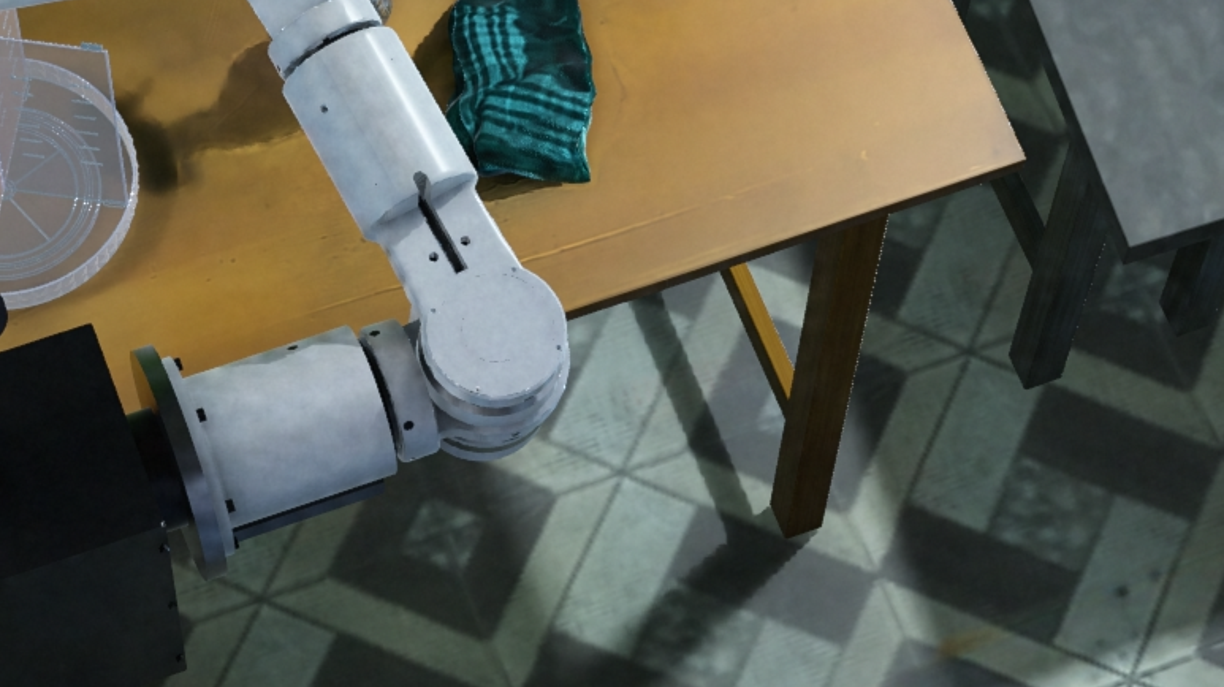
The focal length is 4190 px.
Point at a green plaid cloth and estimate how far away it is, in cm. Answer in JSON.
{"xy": [528, 94], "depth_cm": 358.5}
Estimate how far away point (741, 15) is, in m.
3.694
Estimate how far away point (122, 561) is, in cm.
292.5
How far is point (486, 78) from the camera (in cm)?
358.7
